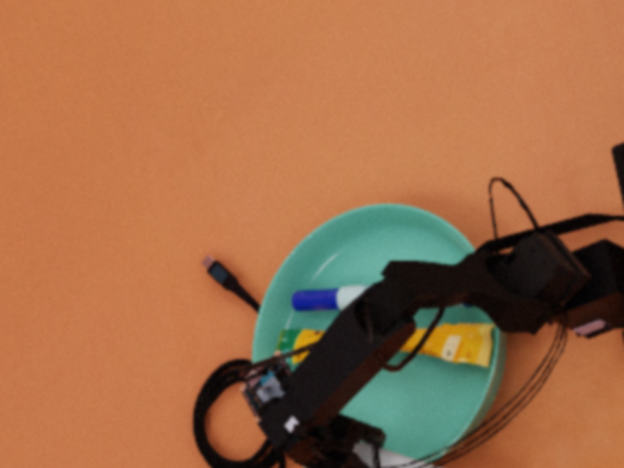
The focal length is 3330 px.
The coiled black cable at (206,401) lies at roughly 2.26 m from the camera.
The yellow packet at (465,337) lies at roughly 2.12 m from the camera.
The point at (121,353) lies at roughly 2.31 m from the camera.
The point at (70,158) lies at roughly 2.37 m from the camera.
